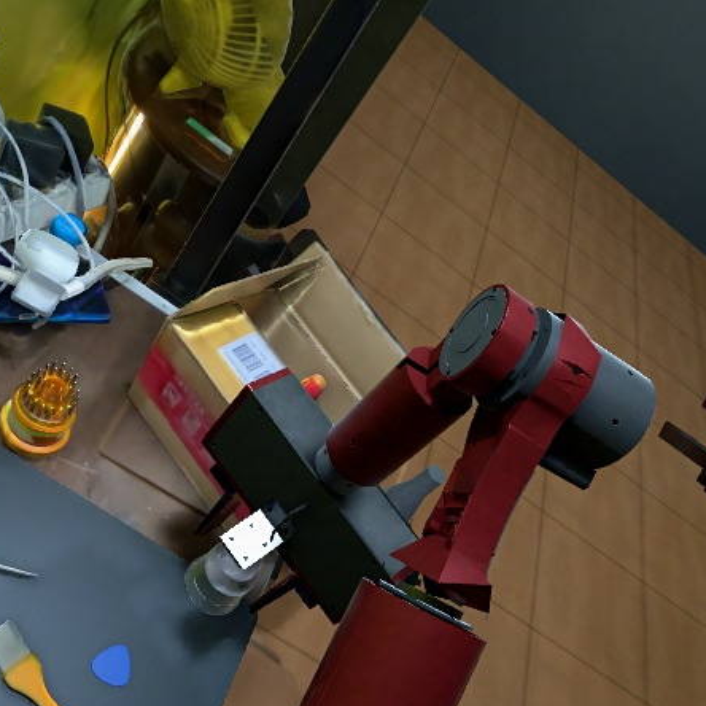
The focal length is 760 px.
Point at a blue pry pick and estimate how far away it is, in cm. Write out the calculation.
Position in the image: (105, 670)
Edge pixels: (101, 680), (128, 652)
Apparent span = √((128 − 101)² + (680 − 652)²) = 39 px
Actual span ≈ 2.8 cm
Depth = focal length × actual span ÷ apparent span = 760 × 2.8 ÷ 39 = 54.6 cm
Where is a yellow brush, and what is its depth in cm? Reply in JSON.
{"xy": [23, 678], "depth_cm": 51.0}
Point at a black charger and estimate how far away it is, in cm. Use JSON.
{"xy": [85, 143], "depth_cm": 71.6}
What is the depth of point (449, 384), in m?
0.40
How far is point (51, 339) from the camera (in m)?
0.67
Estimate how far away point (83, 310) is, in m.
0.70
